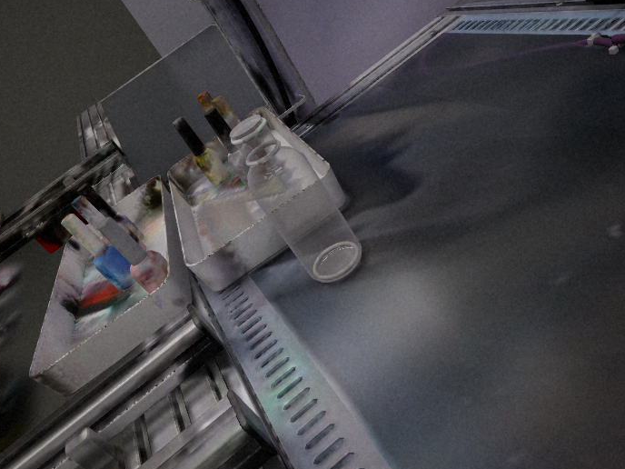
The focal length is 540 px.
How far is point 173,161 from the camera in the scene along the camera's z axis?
79.0cm

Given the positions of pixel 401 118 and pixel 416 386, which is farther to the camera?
pixel 401 118

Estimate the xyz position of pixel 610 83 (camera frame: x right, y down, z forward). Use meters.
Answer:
(0.209, -0.106, 0.375)

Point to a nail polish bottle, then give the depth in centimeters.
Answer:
(143, 262), 44.6 centimeters

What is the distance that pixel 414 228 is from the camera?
0.36m

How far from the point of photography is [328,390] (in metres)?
0.30

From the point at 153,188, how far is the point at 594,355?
0.53 meters

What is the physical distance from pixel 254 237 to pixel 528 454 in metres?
0.26

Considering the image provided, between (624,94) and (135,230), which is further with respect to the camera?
(135,230)

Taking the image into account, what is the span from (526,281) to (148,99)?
1174mm

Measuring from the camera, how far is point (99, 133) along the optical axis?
1293 mm

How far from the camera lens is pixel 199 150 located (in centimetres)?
58.6

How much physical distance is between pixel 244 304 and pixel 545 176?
228 mm

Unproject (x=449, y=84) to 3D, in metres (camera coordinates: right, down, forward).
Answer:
(0.129, -0.141, 0.507)

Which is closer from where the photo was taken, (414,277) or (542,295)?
(542,295)

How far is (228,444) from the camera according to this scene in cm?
26.9

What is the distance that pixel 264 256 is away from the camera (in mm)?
430

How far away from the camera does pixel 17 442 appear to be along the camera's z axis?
1.205 ft
